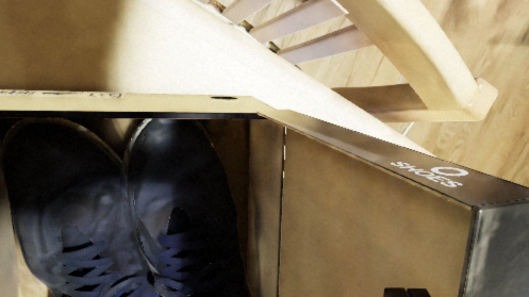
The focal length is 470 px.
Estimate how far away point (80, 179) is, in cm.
38.5
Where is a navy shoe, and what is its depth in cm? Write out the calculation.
Position in the image: (177, 178)
Endpoints: (150, 268), (240, 247)
Size in pixels = √((240 - 150)² + (268 - 247)²) = 92 px
Physical size ≈ 8.4 cm
Depth = focal length × physical size / size in pixels = 470 × 8.4 / 92 = 42.9 cm
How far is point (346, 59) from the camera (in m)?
1.288
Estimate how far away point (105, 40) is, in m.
0.405
